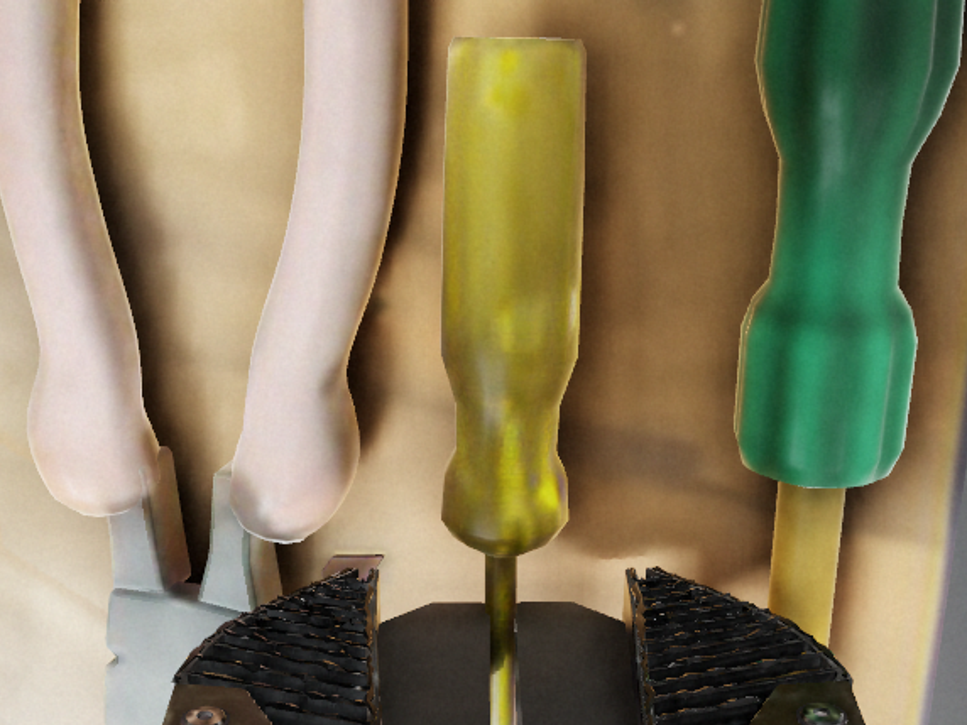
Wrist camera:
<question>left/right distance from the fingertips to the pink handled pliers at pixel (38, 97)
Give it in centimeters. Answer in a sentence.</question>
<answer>Centering the tool tip on the pink handled pliers at pixel (38, 97) calls for a sideways translation of 7 cm to the left.</answer>
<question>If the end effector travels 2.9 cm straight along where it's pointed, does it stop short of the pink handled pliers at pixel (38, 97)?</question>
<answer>No.</answer>
